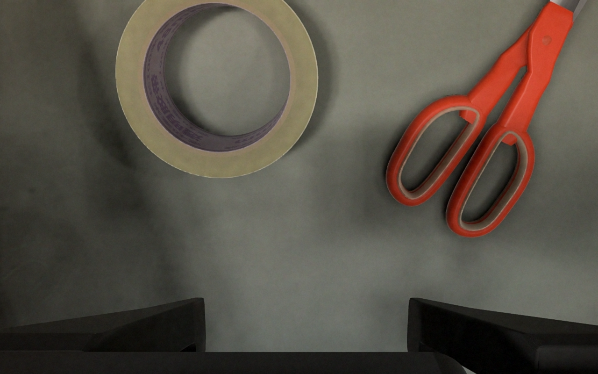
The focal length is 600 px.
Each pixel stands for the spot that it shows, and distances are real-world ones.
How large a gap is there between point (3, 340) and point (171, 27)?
27.1 centimetres

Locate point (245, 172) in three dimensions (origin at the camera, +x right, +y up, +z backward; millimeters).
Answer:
(-28, 8, -325)

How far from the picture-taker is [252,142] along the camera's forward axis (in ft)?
1.073

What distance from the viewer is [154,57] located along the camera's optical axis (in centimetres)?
33.0

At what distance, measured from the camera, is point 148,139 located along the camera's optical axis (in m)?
0.320

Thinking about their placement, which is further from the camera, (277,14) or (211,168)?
(211,168)

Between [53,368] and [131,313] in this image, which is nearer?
[53,368]

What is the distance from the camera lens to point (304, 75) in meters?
0.311

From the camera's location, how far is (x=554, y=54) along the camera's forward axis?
0.345 m

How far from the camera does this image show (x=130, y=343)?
98mm

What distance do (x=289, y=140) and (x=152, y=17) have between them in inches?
3.66

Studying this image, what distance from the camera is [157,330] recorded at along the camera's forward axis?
11.3cm

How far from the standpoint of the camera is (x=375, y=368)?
7.8cm

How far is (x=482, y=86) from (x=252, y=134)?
0.449 feet

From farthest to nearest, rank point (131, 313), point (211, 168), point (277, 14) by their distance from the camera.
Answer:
1. point (211, 168)
2. point (277, 14)
3. point (131, 313)

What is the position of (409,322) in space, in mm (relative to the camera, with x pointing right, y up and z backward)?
(29, -36, -159)

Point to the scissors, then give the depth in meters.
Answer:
(554, 24), 0.341 meters

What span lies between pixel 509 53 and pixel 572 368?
299 mm
